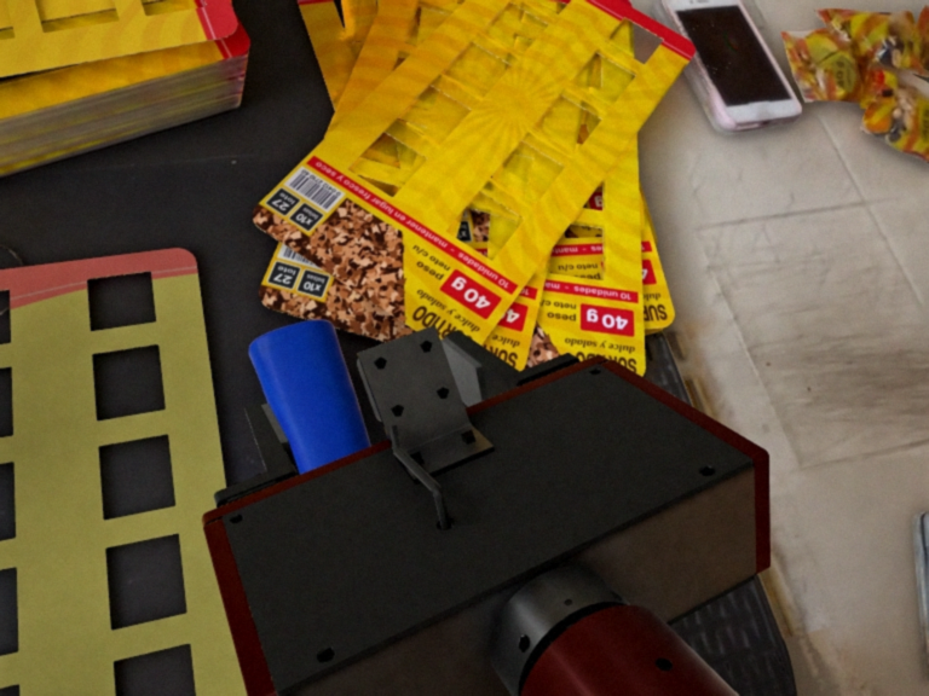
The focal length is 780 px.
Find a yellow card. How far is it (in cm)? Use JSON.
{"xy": [63, 626], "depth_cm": 37.6}
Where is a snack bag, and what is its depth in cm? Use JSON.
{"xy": [866, 39], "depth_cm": 64.1}
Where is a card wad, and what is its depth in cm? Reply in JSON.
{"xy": [11, 141], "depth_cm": 45.2}
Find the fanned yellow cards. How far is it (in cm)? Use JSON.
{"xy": [325, 296], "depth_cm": 46.5}
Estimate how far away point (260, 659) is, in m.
0.184
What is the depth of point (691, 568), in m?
0.221
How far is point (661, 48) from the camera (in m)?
0.595
